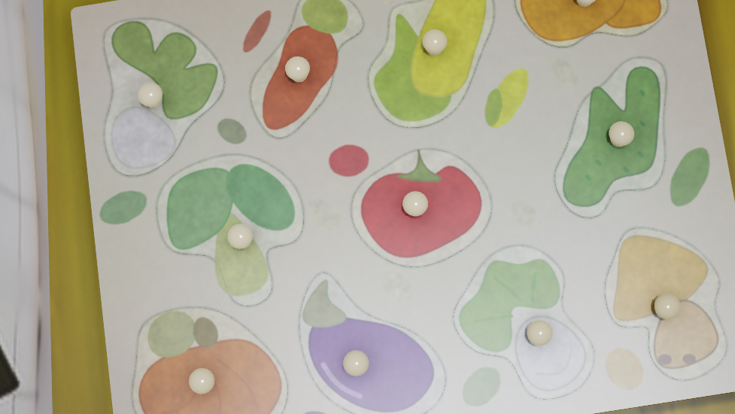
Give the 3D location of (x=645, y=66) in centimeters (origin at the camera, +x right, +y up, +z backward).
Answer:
(13.0, 6.6, -66.3)

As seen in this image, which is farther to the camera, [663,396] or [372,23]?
[372,23]

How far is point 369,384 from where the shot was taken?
63.7cm

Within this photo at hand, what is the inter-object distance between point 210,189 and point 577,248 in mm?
171

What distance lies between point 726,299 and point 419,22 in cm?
19.1

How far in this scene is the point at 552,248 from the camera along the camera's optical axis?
2.123 ft

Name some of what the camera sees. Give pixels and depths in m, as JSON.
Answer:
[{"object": "white vegetable peg puzzle", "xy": [529, 77], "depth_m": 0.664}]

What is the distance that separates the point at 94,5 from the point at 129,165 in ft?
0.27

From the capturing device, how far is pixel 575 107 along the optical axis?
661 millimetres

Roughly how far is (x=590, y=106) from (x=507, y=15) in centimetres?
5.9

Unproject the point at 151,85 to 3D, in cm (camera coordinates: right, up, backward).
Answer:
(-10.0, 5.6, -65.7)

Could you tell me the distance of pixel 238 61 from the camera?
0.67 meters

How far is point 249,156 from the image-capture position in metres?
0.66

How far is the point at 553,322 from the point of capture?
25.19 inches

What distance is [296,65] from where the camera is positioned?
65.6 centimetres

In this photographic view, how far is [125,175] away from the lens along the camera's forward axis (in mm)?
662
